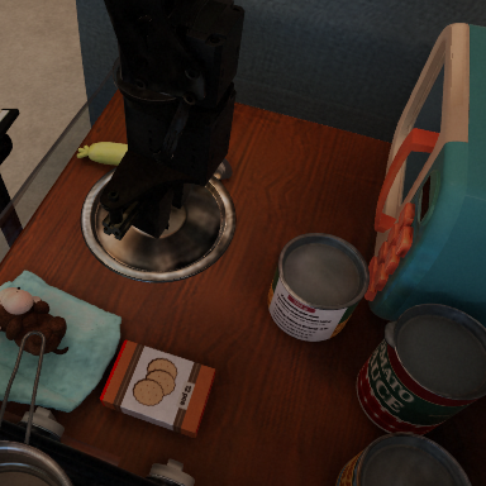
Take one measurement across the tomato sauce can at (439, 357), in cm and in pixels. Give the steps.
True size ~ 9.8 cm
Edges: (374, 423), (475, 322)
Size in pixels = sqrt((475 - 374)**2 + (423 - 322)**2) = 143 px
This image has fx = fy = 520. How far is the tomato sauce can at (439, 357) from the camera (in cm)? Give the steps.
Depth = focal length * true size / size in pixels = 520 * 9.8 / 143 = 35.6 cm
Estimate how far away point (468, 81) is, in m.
0.35
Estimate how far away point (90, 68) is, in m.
0.70
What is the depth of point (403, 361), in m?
0.32
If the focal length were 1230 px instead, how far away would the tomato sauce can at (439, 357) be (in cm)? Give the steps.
Depth = focal length * true size / size in pixels = 1230 * 9.8 / 143 = 84.3 cm
